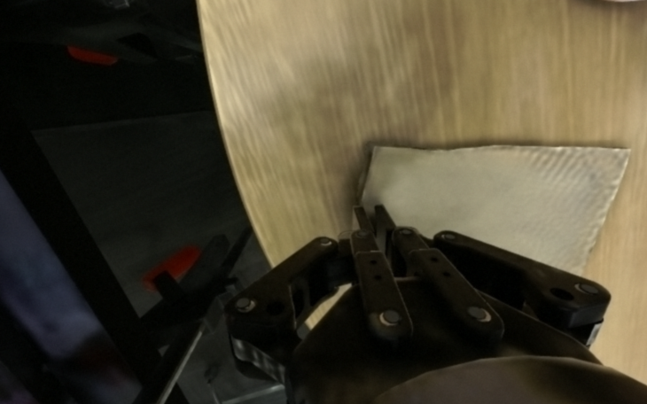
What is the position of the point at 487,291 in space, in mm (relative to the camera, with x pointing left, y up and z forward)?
(-69, -38, 110)

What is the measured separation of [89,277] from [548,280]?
200mm

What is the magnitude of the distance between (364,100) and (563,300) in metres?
0.127

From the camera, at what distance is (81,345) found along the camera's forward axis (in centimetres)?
13.9

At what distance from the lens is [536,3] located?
0.448 ft

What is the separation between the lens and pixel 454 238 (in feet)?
0.392

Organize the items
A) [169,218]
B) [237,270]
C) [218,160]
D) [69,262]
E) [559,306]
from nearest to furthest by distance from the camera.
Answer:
[559,306]
[69,262]
[218,160]
[169,218]
[237,270]

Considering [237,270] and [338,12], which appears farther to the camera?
[237,270]

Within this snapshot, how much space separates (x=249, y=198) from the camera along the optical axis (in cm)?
17.8

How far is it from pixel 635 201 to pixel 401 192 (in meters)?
0.160

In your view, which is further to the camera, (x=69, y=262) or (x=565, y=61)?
(x=565, y=61)

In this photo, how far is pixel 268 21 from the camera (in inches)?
5.52

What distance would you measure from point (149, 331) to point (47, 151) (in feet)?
3.641

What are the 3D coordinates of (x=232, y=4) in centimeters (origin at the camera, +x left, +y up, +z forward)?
(4.8, 10.4, 13.8)

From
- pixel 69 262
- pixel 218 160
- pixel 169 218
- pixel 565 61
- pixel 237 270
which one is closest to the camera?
pixel 69 262

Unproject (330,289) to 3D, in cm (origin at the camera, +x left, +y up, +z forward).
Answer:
(-0.3, -4.1, 12.4)

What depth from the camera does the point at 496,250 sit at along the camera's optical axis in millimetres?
110

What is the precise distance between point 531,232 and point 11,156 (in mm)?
287

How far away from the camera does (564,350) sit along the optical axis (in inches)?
2.72

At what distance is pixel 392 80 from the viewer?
0.150 meters

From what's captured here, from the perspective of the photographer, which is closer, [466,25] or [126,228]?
[466,25]

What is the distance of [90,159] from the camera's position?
0.900m
